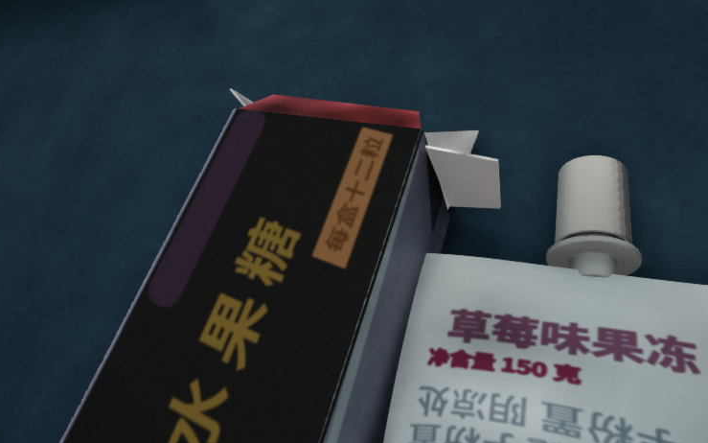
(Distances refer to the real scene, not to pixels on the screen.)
Measured point to point, pixel (252, 400) and pixel (118, 304) are 8 cm apart.
The actual distance between pixel (508, 235) and pixel (457, 347) is close to 4 cm.
From the lens, pixel (508, 235) is about 16 cm away.
Going straight from pixel (277, 100) to pixel (176, 83) covers 8 cm.
Of the pair pixel (176, 83) and pixel (118, 304), the one farther out is pixel (176, 83).
Between pixel (277, 100) and pixel (347, 236), the more distant from the lens is pixel (277, 100).
From where the picture was taken, pixel (457, 347) is about 13 cm away.
The camera is separated from pixel (252, 400) by 11 cm.
